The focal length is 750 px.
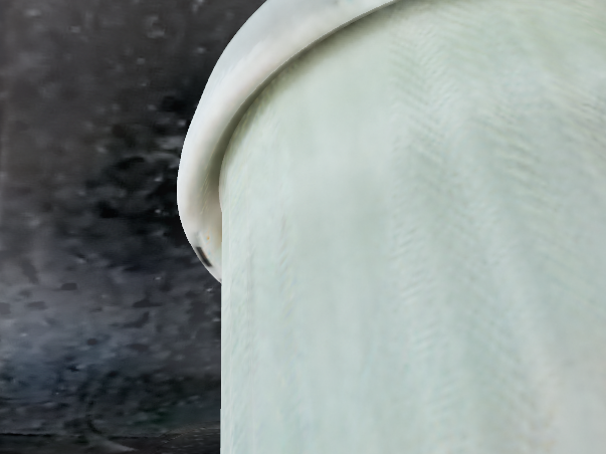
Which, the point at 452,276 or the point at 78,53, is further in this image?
the point at 78,53

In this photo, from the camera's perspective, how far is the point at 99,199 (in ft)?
0.919

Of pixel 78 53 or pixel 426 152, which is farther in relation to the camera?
pixel 78 53

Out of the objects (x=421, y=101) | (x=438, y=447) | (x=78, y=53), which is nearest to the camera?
(x=438, y=447)

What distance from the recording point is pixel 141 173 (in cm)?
27.2

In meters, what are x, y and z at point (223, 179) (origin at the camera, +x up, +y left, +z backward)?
(0.008, 0.014, -0.131)

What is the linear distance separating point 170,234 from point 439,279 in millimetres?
235

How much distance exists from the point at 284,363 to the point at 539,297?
3.0 centimetres

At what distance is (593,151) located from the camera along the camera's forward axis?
0.085 metres

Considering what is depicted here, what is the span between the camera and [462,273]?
79mm

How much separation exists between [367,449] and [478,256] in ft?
0.075

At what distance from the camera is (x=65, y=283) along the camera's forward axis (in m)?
0.322

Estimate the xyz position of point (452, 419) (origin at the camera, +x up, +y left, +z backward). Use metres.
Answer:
(-0.018, -0.014, -0.071)

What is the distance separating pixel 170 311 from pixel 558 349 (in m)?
0.296

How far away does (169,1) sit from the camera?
0.215m

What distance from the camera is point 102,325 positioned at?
13.96 inches

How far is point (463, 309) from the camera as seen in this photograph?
0.252ft

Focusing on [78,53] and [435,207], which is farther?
[78,53]

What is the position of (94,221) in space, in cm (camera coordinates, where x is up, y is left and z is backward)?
(0.2, 8.2, -29.0)

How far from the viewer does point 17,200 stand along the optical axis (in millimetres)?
273

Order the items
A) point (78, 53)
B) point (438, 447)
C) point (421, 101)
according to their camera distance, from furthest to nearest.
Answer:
1. point (78, 53)
2. point (421, 101)
3. point (438, 447)

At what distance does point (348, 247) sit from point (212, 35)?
155 mm
